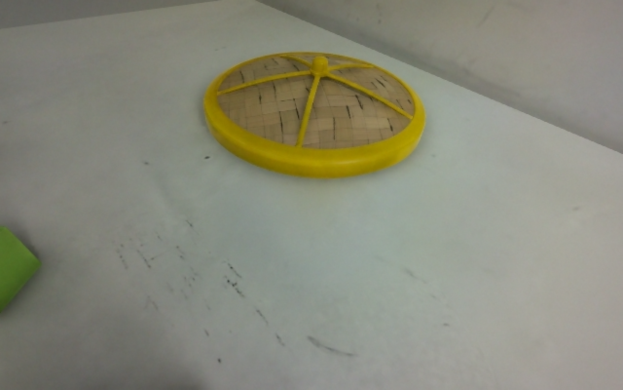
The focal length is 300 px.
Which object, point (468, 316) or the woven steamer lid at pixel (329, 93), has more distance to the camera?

the woven steamer lid at pixel (329, 93)

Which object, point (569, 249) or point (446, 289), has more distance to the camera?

point (569, 249)

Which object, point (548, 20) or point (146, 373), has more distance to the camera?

point (548, 20)

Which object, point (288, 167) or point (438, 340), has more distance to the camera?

point (288, 167)

